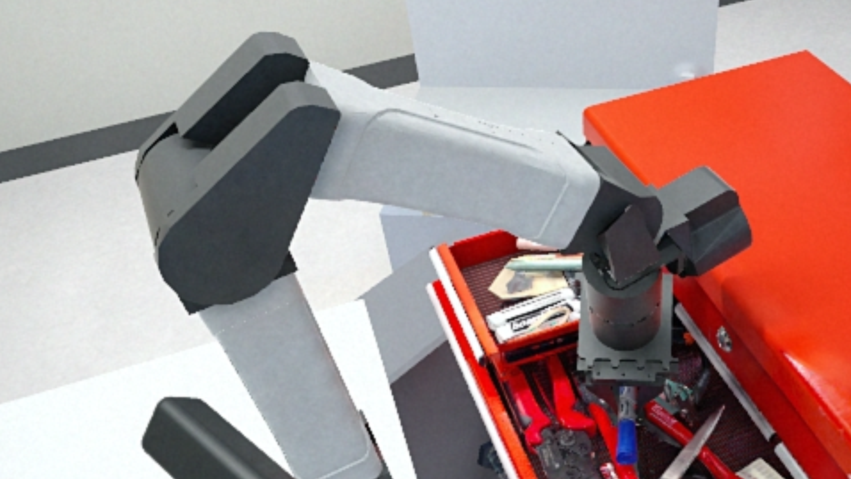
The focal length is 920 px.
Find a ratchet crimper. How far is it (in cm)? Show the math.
Pixel: (583, 470)
Opposite edges: (532, 453), (592, 419)
Span in the image = √((592 − 532)² + (453 − 419)²) = 69 px
Physical span ≈ 6.1 cm
Distance from the camera = focal length × physical span / span in the image = 920 × 6.1 / 69 = 81.3 cm
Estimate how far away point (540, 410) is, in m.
0.834
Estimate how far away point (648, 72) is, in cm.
197.0
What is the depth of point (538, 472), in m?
0.808
